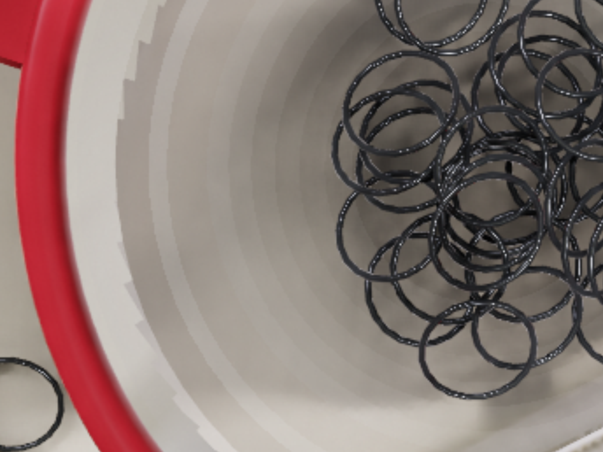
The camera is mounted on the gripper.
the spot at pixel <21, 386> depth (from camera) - 185mm
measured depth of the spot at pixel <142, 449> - 127mm
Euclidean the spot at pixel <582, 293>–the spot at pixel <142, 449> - 73mm
